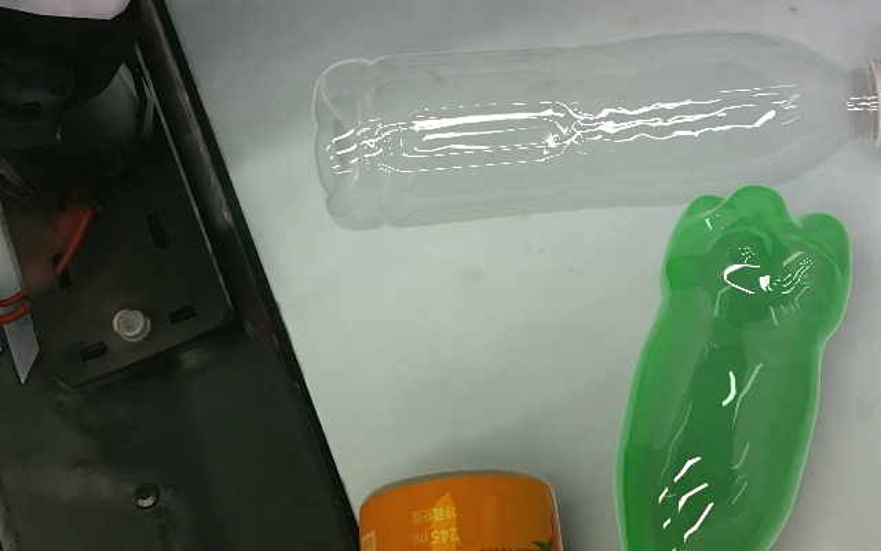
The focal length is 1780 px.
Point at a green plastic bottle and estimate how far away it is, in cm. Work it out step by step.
Position in the image: (760, 387)
Edges: (638, 353), (818, 400)
Span in pixels = √((818 - 638)² + (400 - 353)²) = 186 px
True span ≈ 5.9 cm
Depth = focal length · true span / span in pixels = 1780 · 5.9 / 186 = 56.5 cm
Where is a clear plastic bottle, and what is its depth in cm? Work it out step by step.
Position in the image: (460, 167)
Edges: (591, 42), (605, 209)
Span in pixels = √((605 - 591)² + (209 - 42)²) = 168 px
True span ≈ 5.8 cm
Depth = focal length · true span / span in pixels = 1780 · 5.8 / 168 = 61.5 cm
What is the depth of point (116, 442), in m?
0.647
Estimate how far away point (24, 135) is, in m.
0.590
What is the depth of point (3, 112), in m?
0.565
